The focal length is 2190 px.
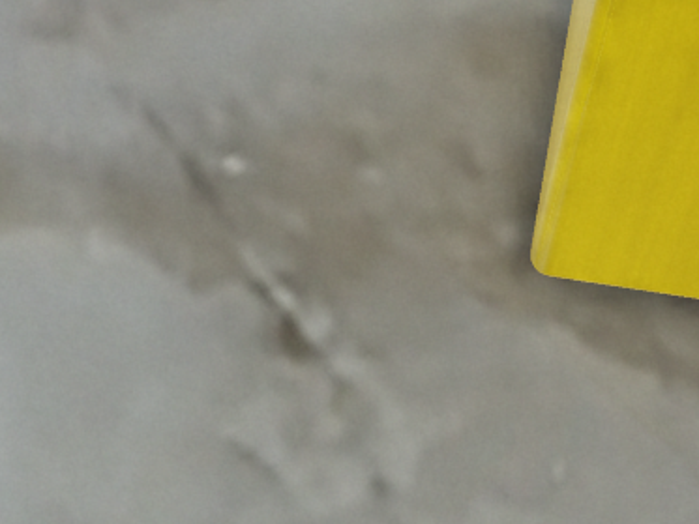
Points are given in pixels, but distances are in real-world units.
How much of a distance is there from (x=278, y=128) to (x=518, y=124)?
1.6cm

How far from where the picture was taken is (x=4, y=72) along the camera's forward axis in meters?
0.149

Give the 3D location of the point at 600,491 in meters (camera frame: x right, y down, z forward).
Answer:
(0.018, 0.016, 0.155)

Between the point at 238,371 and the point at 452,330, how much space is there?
15mm

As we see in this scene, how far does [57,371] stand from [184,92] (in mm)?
22

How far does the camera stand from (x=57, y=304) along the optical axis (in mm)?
154

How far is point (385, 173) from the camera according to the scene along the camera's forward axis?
149mm

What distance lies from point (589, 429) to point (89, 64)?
0.139 feet

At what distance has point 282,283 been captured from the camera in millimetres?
152

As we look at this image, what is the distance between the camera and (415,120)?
14.8 cm

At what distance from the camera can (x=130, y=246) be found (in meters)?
0.152

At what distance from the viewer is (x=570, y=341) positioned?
15.2 cm

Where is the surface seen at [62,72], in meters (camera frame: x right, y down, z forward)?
(-0.019, -0.013, 0.148)

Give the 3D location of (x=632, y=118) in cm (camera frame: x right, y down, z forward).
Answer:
(1.6, -0.8, 12.8)

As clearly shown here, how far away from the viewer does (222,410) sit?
0.510 ft

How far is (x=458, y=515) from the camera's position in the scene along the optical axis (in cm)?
15.7
